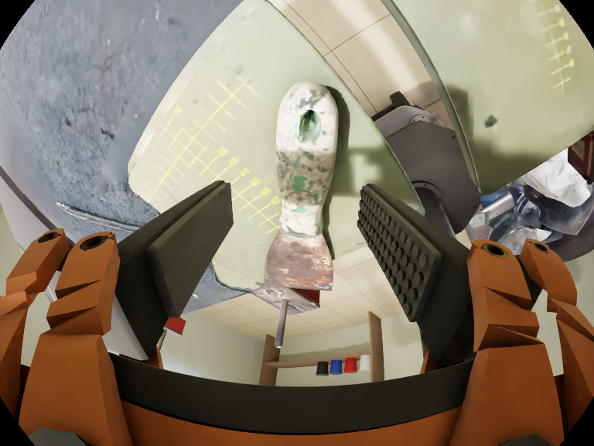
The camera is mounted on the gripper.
Using depth, how far is point <81, 86> from the rusty scraper near <302, 129>?

Estimated: 17.0 cm.

Using depth, how far is point <127, 132> from point <511, 75>?

Estimated: 25.2 cm.

Using depth, how far is point <122, 320> from point <526, 260>?

Estimated: 8.4 cm.

Using depth, how far is point <145, 172> from point <313, 77>?

Estimated: 14.1 cm.

